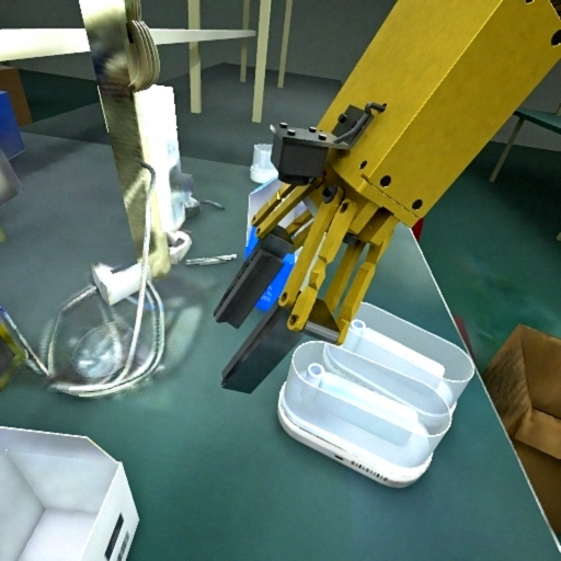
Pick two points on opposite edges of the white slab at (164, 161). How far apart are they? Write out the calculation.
Physical span ≈ 19.2 cm
Opposite edges: (158, 99), (172, 233)
Span in the image = √((172 − 158)² + (233 − 99)²) = 135 px
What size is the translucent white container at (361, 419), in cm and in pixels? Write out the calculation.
Physical span ≈ 15.8 cm
Opposite edges: (289, 368), (438, 442)
Span in the image = √((438 − 289)² + (442 − 368)²) = 166 px
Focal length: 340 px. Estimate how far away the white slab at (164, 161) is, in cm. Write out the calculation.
Distance = focal length × physical span ÷ span in the image = 340 × 19.2 ÷ 135 = 48.4 cm
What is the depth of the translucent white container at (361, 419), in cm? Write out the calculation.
Distance = focal length × physical span ÷ span in the image = 340 × 15.8 ÷ 166 = 32.4 cm
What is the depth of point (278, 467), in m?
0.376
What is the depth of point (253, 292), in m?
0.258
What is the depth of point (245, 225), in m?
0.813
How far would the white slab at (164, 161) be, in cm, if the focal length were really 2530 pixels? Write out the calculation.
Distance = focal length × physical span ÷ span in the image = 2530 × 19.2 ÷ 135 = 359.8 cm
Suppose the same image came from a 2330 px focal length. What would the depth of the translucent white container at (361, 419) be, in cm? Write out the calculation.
Distance = focal length × physical span ÷ span in the image = 2330 × 15.8 ÷ 166 = 221.8 cm
